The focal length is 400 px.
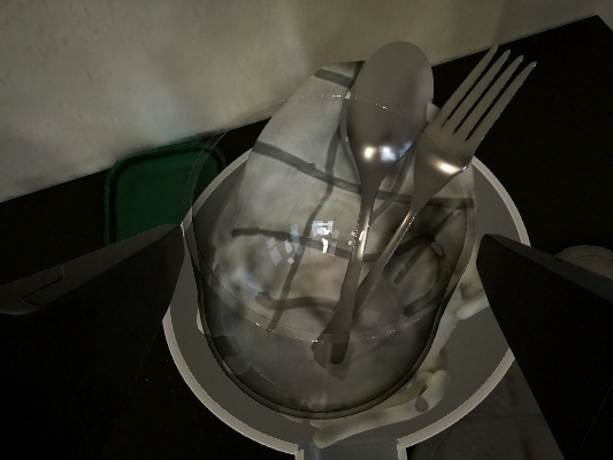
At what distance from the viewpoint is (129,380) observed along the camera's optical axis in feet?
0.289

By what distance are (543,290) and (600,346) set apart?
16 millimetres

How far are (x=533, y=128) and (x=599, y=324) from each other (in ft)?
0.924

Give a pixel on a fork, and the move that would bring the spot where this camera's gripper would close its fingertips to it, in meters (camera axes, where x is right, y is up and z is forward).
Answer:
(466,152), offset (0.054, 0.035, 0.039)

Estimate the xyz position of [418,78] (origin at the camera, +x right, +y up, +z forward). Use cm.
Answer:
(4.5, 6.1, 16.0)

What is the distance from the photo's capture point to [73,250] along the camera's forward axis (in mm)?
291

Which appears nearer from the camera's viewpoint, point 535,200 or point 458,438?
point 458,438

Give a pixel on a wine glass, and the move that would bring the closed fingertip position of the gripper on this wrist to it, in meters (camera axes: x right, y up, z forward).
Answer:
[309,202], offset (-0.006, 0.017, 0.067)

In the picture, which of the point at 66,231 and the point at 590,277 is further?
the point at 66,231

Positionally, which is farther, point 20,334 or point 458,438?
point 458,438

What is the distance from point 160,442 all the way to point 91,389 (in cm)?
19.3

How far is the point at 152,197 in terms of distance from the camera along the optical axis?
0.987 ft

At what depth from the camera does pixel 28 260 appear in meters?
0.290

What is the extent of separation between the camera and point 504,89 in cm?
32.2

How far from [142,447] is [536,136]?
343mm

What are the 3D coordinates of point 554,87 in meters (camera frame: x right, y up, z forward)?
(0.202, 0.116, 0.319)

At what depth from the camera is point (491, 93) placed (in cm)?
15.3

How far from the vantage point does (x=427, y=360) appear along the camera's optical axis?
171 millimetres

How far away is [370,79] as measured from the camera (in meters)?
0.164
